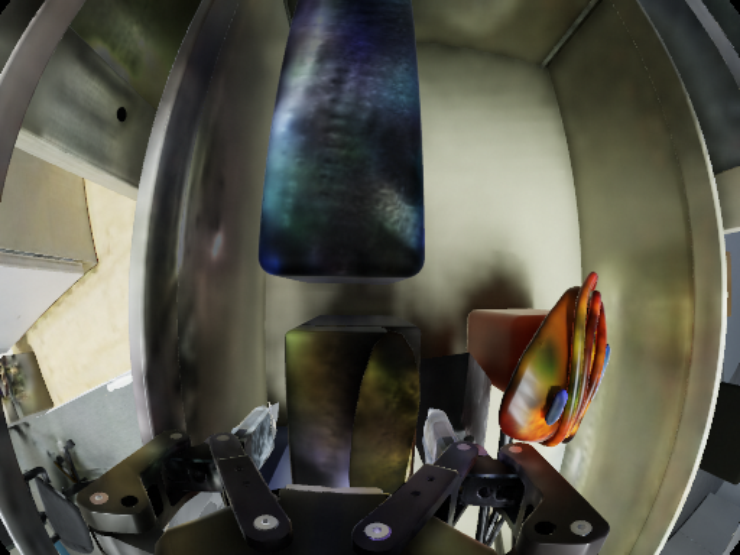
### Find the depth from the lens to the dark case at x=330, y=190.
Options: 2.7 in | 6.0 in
6.0 in

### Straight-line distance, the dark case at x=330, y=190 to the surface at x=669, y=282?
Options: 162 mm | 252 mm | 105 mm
252 mm

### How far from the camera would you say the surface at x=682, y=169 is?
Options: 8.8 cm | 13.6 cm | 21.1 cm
13.6 cm

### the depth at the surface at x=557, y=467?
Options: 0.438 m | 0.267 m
0.267 m

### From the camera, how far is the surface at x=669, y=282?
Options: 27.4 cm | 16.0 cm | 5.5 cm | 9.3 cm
16.0 cm

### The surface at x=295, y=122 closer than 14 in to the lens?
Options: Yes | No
Yes

